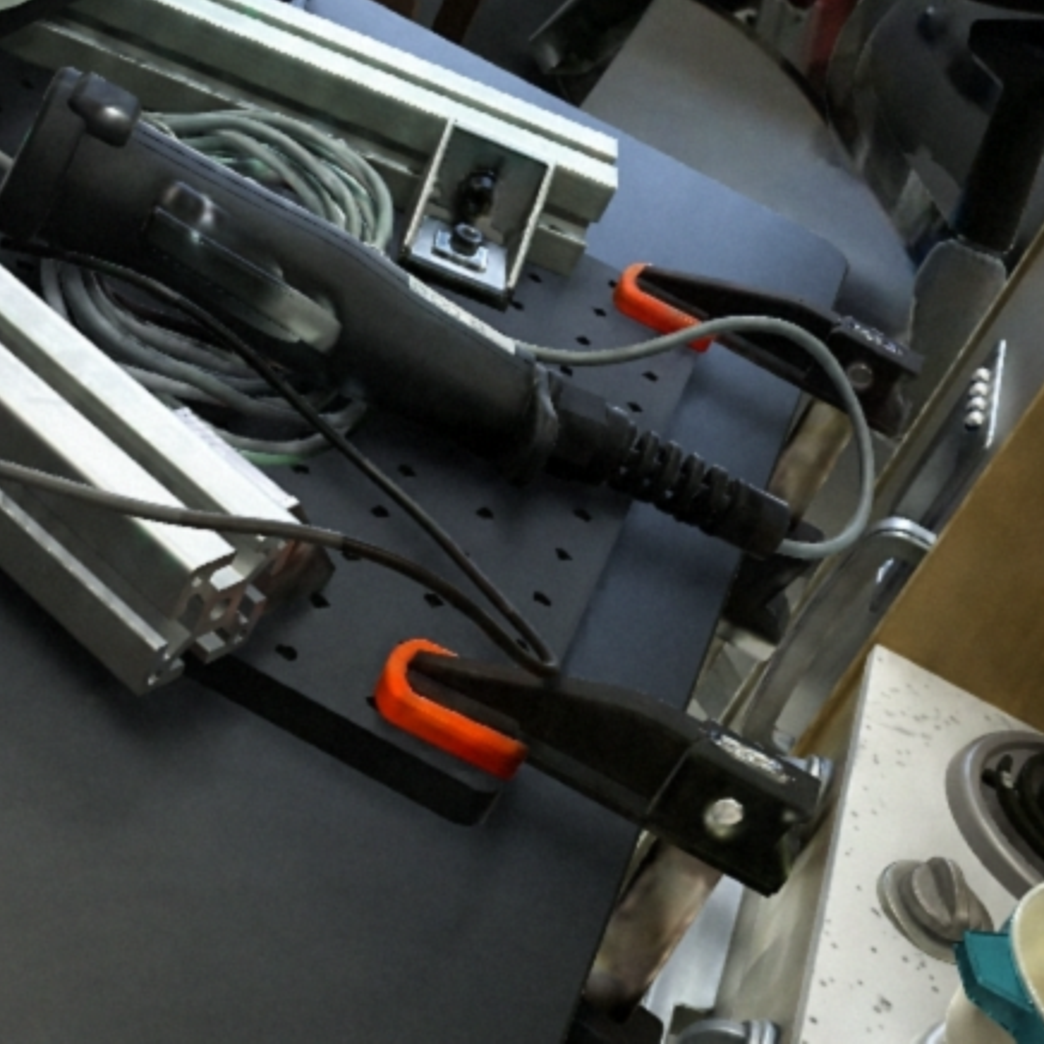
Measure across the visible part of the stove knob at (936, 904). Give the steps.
Physical span ≈ 2.5 cm
Edges: (917, 915), (969, 886)
Span in the image = √((969 - 917)² + (915 - 886)²) = 60 px
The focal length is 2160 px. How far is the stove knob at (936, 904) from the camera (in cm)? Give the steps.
Distance from the camera = focal length × physical span / span in the image = 2160 × 2.5 / 60 = 90.0 cm
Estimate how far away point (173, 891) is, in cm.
47.0
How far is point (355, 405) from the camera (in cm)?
62.0
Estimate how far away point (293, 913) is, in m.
0.48
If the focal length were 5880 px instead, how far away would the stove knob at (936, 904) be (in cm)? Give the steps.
Distance from the camera = focal length × physical span / span in the image = 5880 × 2.5 / 60 = 245.0 cm
